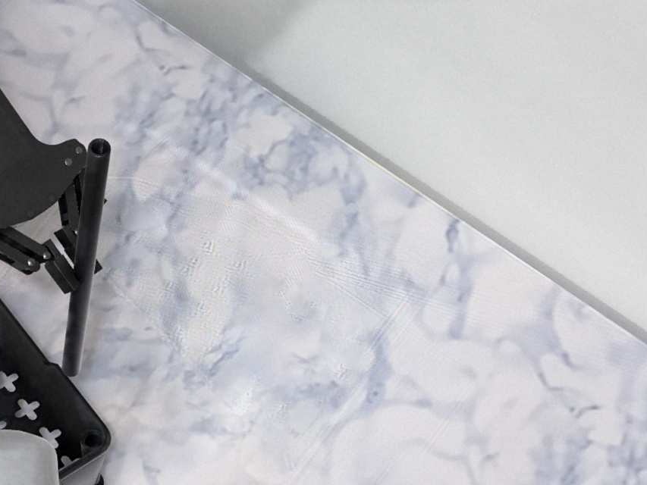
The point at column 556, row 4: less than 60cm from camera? No
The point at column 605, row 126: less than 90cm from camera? No
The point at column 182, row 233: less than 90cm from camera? No
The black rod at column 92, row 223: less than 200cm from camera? Yes
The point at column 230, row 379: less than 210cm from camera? Yes
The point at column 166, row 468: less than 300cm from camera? Yes
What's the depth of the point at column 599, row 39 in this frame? Approximately 125cm
